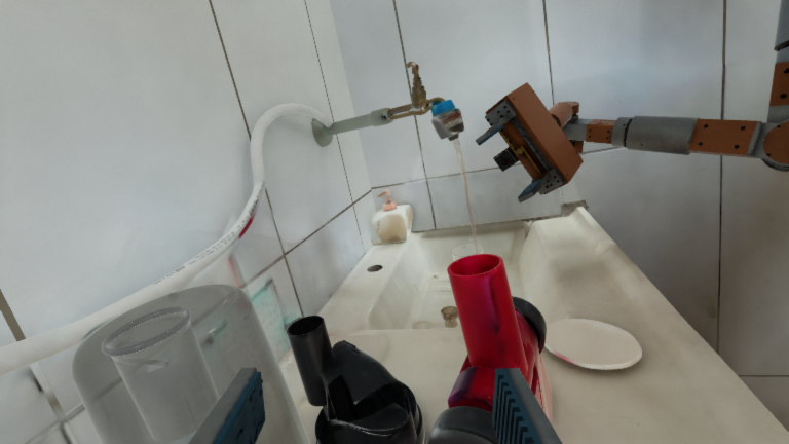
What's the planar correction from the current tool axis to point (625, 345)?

Move the gripper 25.5 cm right and 12.5 cm down.

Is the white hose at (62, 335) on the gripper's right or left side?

Easy: left.

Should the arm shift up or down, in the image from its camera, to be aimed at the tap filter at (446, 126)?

Looks like up.

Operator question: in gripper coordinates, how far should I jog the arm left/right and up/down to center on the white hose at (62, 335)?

It's 19.0 cm left and 1.7 cm down.

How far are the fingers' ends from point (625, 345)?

Distance is 36.5 cm.

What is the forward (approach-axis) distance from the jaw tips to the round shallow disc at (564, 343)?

25.1 cm in the pointing direction.

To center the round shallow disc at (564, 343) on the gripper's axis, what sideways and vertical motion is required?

You'd move 20.0 cm right and 13.5 cm down.

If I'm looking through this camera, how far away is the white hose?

It's about 21.4 cm away.

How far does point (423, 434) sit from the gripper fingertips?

roughly 24.3 cm

